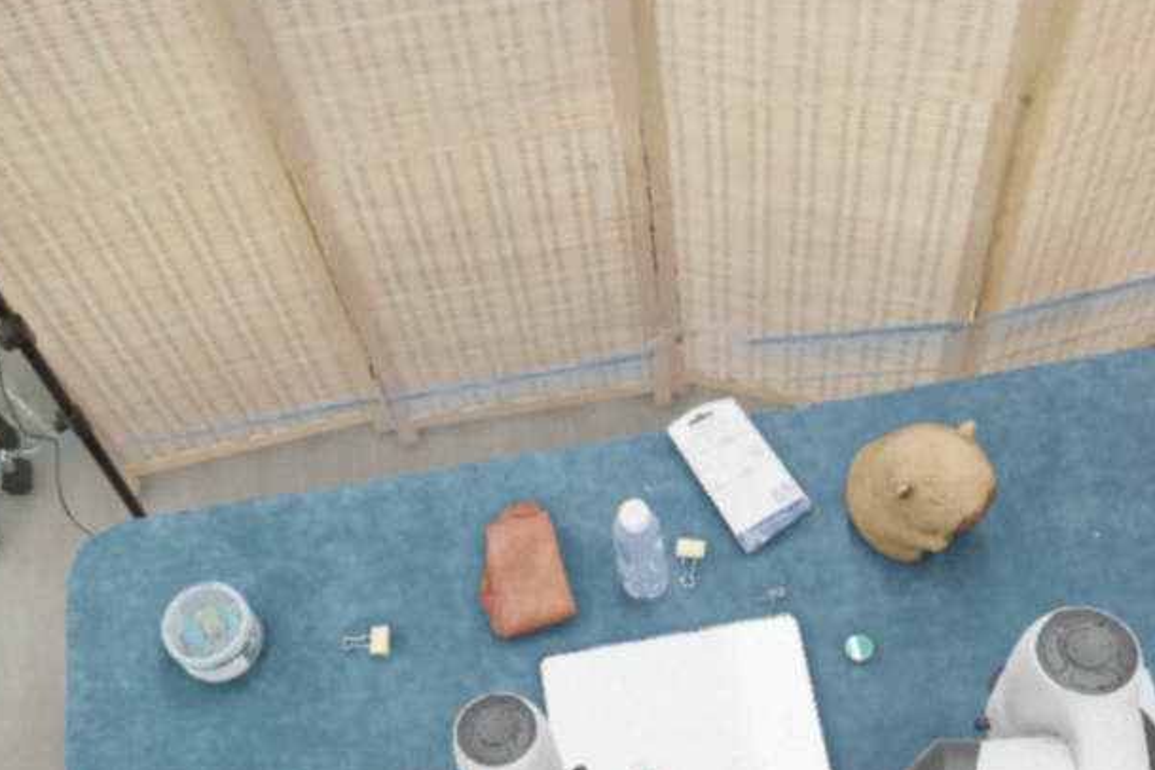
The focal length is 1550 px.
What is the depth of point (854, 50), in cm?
189.3
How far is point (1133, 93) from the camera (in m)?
1.98
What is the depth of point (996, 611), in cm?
176.3
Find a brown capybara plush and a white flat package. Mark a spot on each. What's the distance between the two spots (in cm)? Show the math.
Brown capybara plush: pixel (945, 469), depth: about 164.7 cm
White flat package: pixel (757, 516), depth: about 182.2 cm
Gap in the image plane: about 18.9 cm
Depth gap = 182.2 - 164.7 = 17.5 cm
Total distance = sqrt(gap in the image plane^2 + depth gap^2) = sqrt(18.9^2 + 17.5^2) = 25.8 cm
